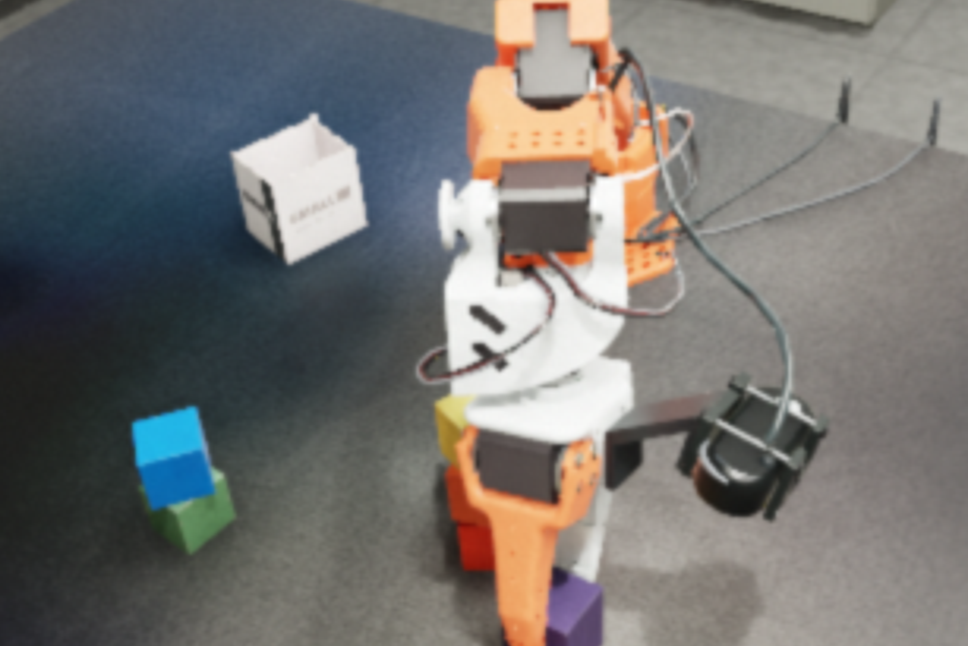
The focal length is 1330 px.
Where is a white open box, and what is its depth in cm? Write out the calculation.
Location: (307, 174)
Edge pixels: (246, 215), (355, 162)
Span in the image = √((355 − 246)² + (215 − 162)²) = 121 px
Physical span ≈ 7.7 cm
Distance from the camera = focal length × physical span ÷ span in the image = 1330 × 7.7 ÷ 121 = 84.6 cm
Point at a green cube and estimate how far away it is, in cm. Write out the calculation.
Location: (193, 527)
Edge pixels: (151, 523), (229, 502)
Span in the image = √((229 − 151)² + (523 − 502)²) = 81 px
Physical span ≈ 3.7 cm
Distance from the camera = focal length × physical span ÷ span in the image = 1330 × 3.7 ÷ 81 = 60.8 cm
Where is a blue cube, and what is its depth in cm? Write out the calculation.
Location: (171, 464)
Edge pixels: (161, 416), (184, 501)
Span in the image = √((184 − 161)² + (501 − 416)²) = 88 px
Physical span ≈ 4.0 cm
Distance from the camera = focal length × physical span ÷ span in the image = 1330 × 4.0 ÷ 88 = 60.5 cm
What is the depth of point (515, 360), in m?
0.466
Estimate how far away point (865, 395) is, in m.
0.681
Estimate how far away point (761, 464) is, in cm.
42.8
